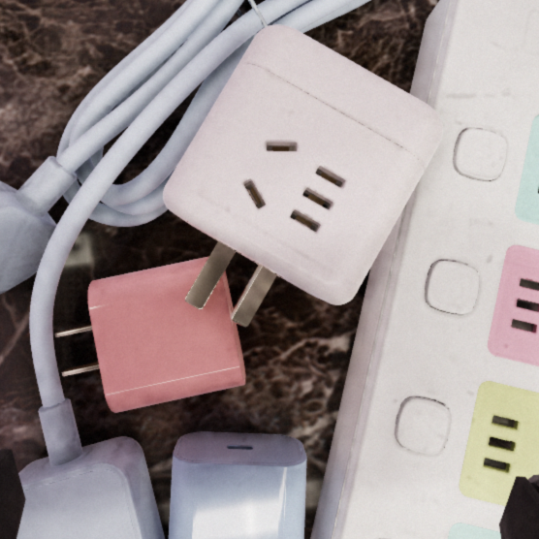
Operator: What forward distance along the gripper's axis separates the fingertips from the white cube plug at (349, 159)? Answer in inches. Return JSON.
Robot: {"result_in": 2.1}
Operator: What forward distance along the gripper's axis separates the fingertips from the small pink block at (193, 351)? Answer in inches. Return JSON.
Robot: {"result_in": 1.9}
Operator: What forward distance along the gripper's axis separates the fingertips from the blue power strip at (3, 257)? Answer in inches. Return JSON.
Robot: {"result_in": 2.5}
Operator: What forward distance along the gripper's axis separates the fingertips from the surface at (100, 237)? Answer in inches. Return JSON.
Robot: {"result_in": 3.5}
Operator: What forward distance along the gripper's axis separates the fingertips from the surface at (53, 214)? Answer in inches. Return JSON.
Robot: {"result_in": 3.7}
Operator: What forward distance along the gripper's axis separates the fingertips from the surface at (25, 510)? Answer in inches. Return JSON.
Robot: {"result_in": 0.9}
